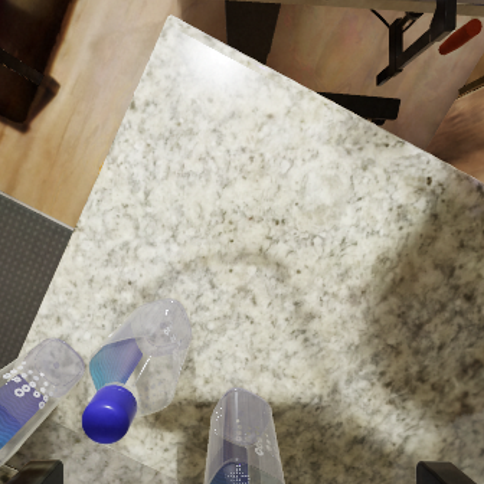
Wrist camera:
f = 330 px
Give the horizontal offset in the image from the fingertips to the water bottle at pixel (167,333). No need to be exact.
left: 5 centimeters
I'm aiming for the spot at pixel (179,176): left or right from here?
left
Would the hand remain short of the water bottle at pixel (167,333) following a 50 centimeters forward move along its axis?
no
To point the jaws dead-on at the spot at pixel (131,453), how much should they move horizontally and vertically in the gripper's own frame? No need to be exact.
left: 12 centimeters, then down: 17 centimeters
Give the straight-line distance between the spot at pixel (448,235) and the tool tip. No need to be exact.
37 centimeters
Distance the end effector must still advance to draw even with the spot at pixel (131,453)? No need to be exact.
33 centimeters
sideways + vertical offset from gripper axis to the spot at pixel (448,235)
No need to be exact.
right: 24 centimeters, then up: 9 centimeters
